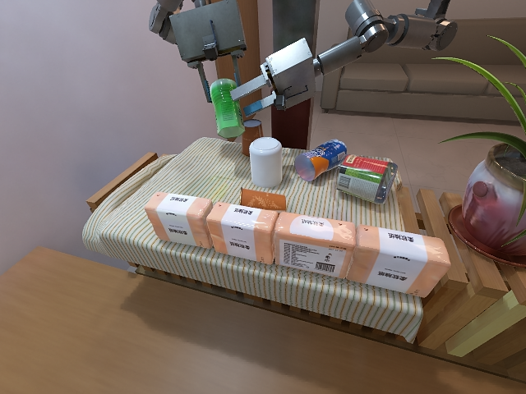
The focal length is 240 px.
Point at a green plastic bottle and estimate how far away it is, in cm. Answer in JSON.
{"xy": [219, 96], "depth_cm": 52.8}
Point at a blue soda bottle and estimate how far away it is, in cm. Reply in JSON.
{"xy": [330, 158], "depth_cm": 55.0}
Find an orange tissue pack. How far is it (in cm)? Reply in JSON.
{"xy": [419, 270], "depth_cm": 30.8}
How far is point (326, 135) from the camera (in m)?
2.375
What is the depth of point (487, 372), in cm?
51.5
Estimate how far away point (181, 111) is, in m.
1.515
